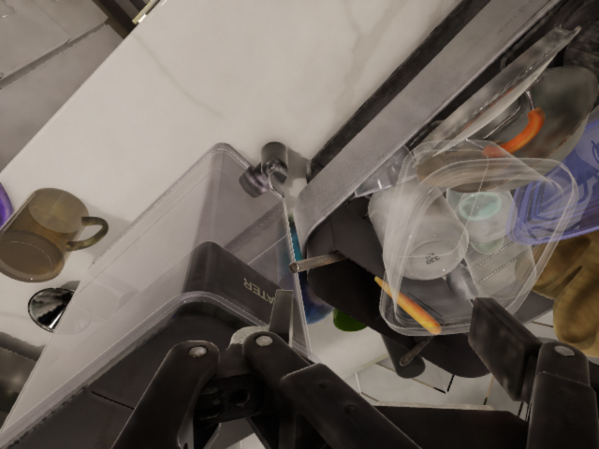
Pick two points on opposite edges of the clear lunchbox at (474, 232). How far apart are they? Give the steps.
Physical size ~ 15.0 cm
Endpoints: (446, 333), (500, 146)
Size in pixels = sqrt((500 - 446)**2 + (333 - 146)**2) = 195 px
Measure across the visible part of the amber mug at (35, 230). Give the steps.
Physical size ~ 7.3 cm
Endpoints: (14, 212), (68, 259)
Size in pixels = sqrt((68 - 14)**2 + (259 - 212)**2) = 72 px
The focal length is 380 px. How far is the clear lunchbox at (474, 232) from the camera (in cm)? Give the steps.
Distance = focal length * physical size / size in pixels = 380 * 15.0 / 195 = 29.2 cm
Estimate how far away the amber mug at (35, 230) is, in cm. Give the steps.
Distance = focal length * physical size / size in pixels = 380 * 7.3 / 72 = 38.5 cm
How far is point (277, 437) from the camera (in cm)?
10.6
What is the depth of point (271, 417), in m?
0.113
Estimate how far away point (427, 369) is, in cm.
64.8
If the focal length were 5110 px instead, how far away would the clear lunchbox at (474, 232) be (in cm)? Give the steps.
Distance = focal length * physical size / size in pixels = 5110 * 15.0 / 195 = 393.1 cm
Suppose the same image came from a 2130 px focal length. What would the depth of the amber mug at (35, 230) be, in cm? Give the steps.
Distance = focal length * physical size / size in pixels = 2130 * 7.3 / 72 = 216.0 cm
